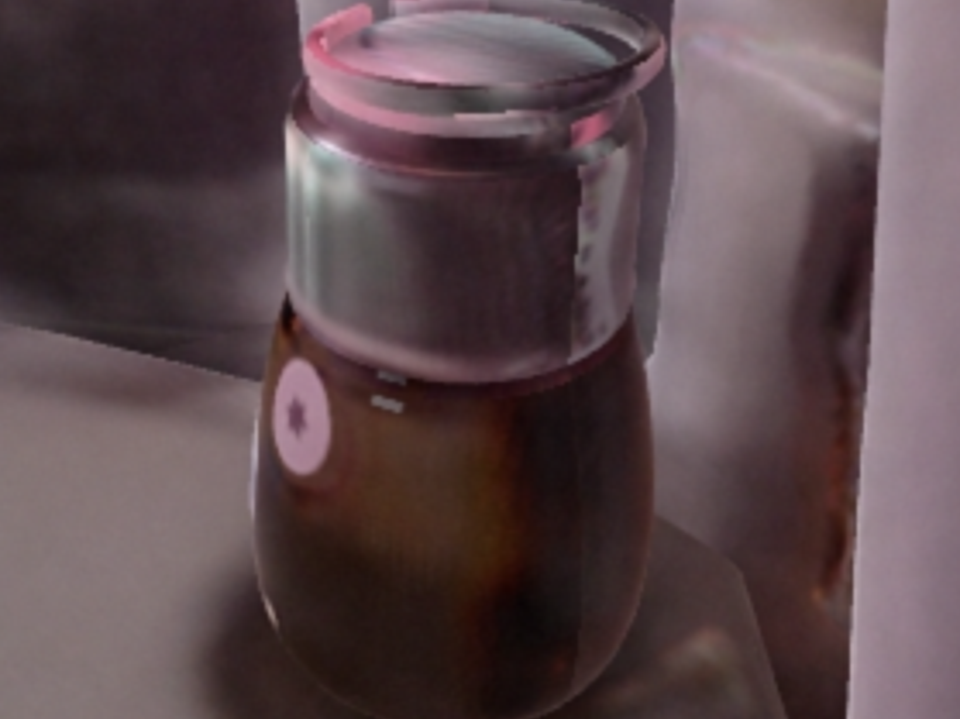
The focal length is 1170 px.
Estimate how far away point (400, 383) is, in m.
0.195
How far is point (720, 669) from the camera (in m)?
0.254
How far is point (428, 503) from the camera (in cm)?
19.9
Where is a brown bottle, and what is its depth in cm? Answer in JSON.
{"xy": [411, 562], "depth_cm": 20.4}
